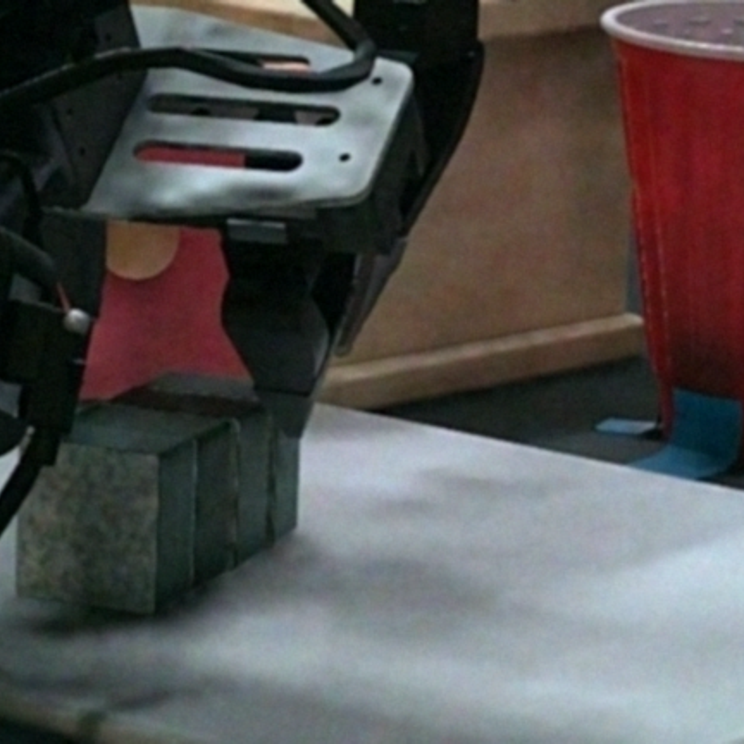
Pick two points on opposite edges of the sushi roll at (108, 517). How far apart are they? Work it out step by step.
Physical span ≈ 4.2 cm
Opposite edges: (96, 607), (120, 428)
Span in pixels = sqrt((120 - 96)^2 + (607 - 428)^2) = 181 px
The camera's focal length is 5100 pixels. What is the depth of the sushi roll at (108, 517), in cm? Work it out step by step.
Distance from the camera = focal length * physical span / span in pixels = 5100 * 4.2 / 181 = 118.3 cm
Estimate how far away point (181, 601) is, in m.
1.195
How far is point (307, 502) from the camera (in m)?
1.294
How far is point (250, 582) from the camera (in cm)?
121.4
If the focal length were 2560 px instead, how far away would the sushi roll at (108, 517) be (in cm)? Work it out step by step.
Distance from the camera = focal length * physical span / span in pixels = 2560 * 4.2 / 181 = 59.4 cm
